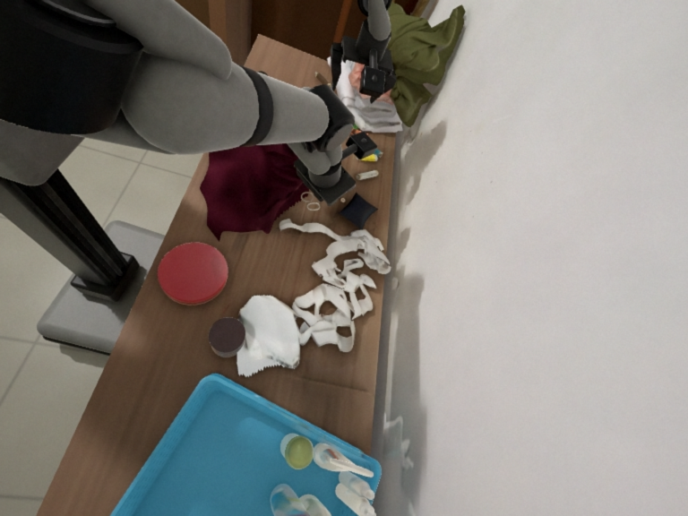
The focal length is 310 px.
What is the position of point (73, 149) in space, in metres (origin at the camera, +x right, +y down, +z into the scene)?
(-0.448, -0.180, 0.513)

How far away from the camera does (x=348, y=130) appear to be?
40.4cm

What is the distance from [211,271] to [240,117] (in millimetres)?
373

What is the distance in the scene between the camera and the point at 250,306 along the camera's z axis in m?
0.55

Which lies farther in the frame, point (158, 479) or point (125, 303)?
point (125, 303)

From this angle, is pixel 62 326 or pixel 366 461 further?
pixel 62 326

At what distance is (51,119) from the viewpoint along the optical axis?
0.17 meters

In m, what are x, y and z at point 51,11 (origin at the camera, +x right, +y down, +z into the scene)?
(-0.131, -0.111, 0.139)

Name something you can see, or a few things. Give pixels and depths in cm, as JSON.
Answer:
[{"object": "tangled white elastic band", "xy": [321, 333], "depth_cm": 56.0}, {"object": "white crumpled pouch", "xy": [280, 330], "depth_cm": 54.9}, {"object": "dark pincushion", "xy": [356, 212], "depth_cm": 69.9}]

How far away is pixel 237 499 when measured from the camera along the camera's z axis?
0.45 metres

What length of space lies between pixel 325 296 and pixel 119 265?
2.806 ft

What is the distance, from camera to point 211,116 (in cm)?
20.5

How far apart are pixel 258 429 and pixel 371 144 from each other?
0.51 meters

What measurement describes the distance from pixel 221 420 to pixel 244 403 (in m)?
0.04

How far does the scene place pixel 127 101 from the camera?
0.623 feet

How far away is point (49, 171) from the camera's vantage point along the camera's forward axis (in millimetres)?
482

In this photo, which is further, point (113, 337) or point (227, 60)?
point (113, 337)

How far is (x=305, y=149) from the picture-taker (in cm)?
45.5
